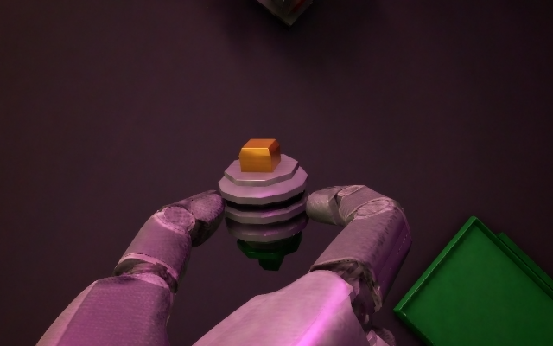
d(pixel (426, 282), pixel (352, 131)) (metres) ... 0.134
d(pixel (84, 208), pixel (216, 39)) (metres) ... 0.174
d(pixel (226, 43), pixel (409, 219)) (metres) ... 0.209
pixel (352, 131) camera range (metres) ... 0.418
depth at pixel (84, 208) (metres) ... 0.365
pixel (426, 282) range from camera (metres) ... 0.388
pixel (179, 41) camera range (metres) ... 0.415
